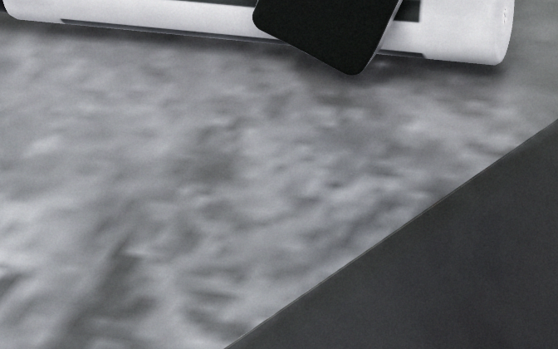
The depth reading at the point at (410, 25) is 44.3 cm.
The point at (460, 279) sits 32.9 cm from the camera.
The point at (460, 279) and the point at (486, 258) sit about 0.6 cm from each other.
